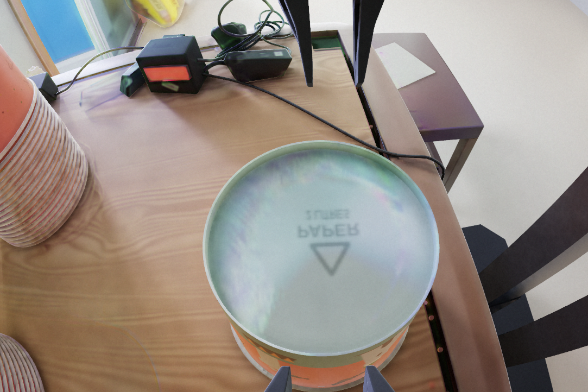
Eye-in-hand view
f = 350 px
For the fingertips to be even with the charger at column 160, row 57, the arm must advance 0.34 m.
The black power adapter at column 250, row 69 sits 0.41 m from the gripper's fingertips.
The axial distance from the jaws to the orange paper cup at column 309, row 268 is 0.07 m.
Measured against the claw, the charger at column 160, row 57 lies left.
